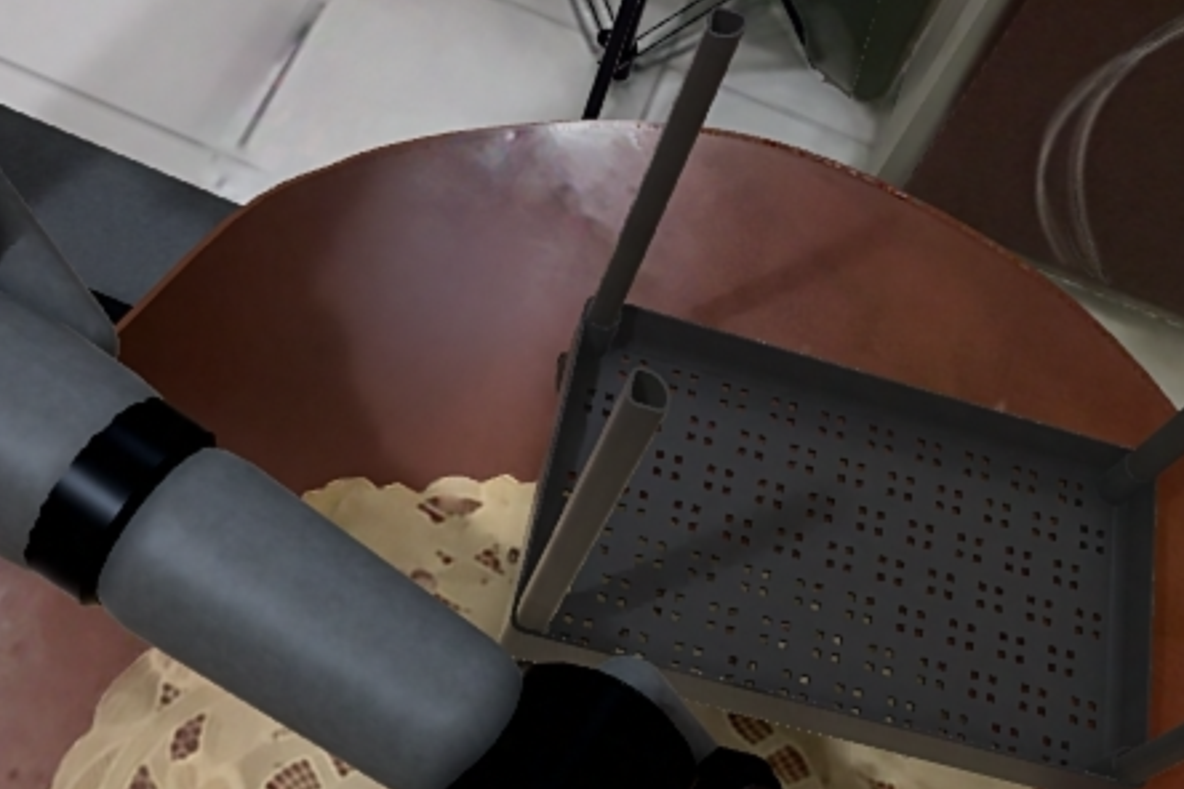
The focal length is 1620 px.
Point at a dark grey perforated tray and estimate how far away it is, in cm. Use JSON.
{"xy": [1052, 459], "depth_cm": 78.7}
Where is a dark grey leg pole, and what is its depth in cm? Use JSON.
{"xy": [1180, 427], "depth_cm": 72.7}
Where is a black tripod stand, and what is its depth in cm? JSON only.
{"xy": [614, 54], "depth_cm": 147.1}
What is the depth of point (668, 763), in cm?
47.7
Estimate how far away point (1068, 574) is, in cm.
76.3
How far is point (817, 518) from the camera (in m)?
0.742
